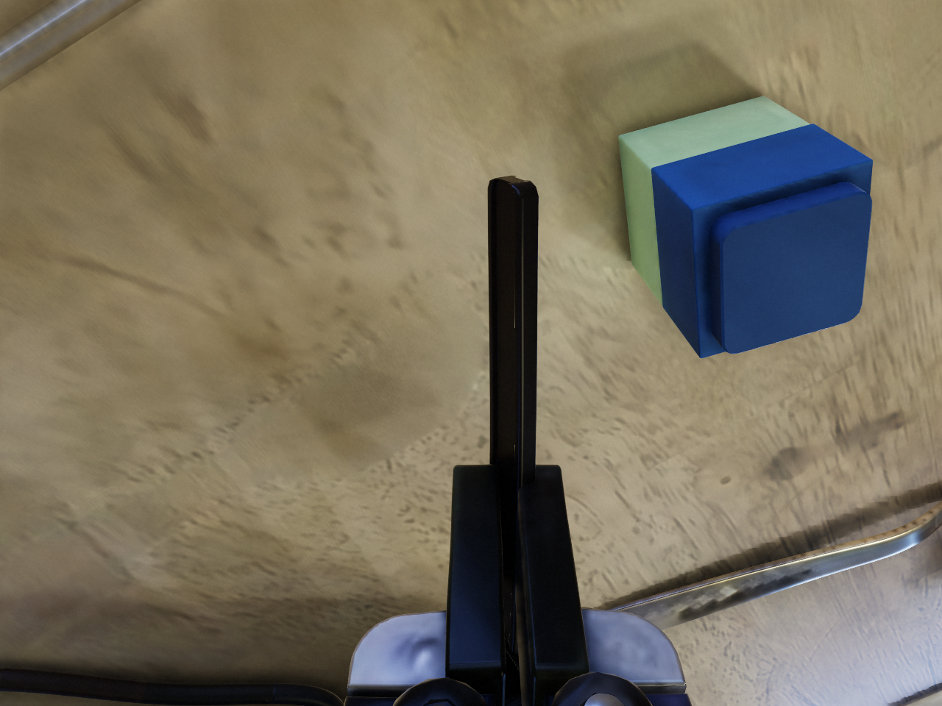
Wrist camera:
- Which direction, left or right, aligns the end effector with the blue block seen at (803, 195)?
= right
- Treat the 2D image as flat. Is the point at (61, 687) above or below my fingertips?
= below
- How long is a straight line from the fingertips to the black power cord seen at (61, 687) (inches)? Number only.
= 6.3
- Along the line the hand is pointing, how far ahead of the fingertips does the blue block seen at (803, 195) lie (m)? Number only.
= 0.033
